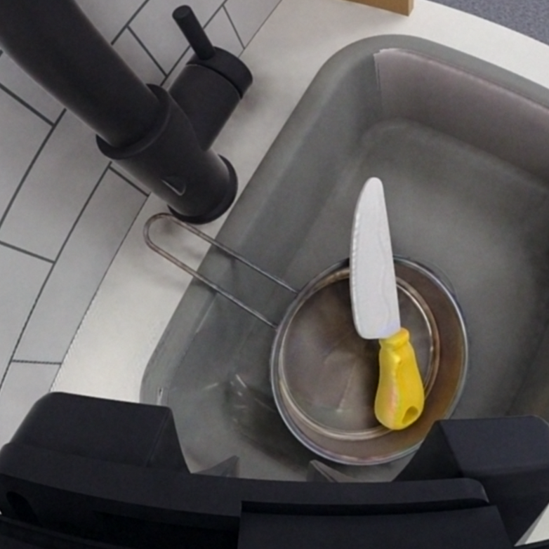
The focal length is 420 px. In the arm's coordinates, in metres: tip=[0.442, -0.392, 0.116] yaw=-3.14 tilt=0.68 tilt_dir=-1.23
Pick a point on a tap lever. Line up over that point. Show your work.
Tap lever: at (187, 24)
Going straight down, the gripper lands at: (306, 437)
Offset right in the image ≈ -0.027 m
Offset up in the image ≈ 0.155 m
Image right, in the arm's axes = (cos(yaw), sin(yaw)) = (cos(-3.14), sin(-3.14)) = (-1.000, -0.002)
Image up, in the arm's axes = (-sin(yaw), cos(yaw)) = (0.002, -1.000)
Move = offset right * image right + offset up * image up = -0.027 * (-1.000, -0.002) + 0.155 * (0.002, -1.000) = (0.027, -0.155) m
Target = tip + move = (0.442, -0.392) + (0.027, -0.155) = (0.469, -0.547) m
Length of the move = sqrt(0.027^2 + (-0.155)^2) = 0.157 m
Already lined up (within 0.02 m)? 0.157 >= 0.02, so no
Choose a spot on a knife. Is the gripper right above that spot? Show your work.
Knife: at (399, 398)
Going straight down, the gripper lands at: (306, 437)
Offset right in the image ≈ 0.049 m
Offset up in the image ≈ 0.027 m
Image right, in the arm's axes = (cos(yaw), sin(yaw)) = (cos(-3.14), sin(-3.14)) = (-1.000, -0.002)
Image up, in the arm's axes = (-sin(yaw), cos(yaw)) = (0.002, -1.000)
Move = offset right * image right + offset up * image up = 0.049 * (-1.000, -0.002) + 0.027 * (0.002, -1.000) = (-0.049, -0.027) m
Target = tip + move = (0.442, -0.392) + (-0.049, -0.027) = (0.393, -0.419) m
Length of the move = sqrt((-0.049)^2 + (-0.027)^2) = 0.056 m
Lined up (within 0.02 m)? 0.056 >= 0.02, so no
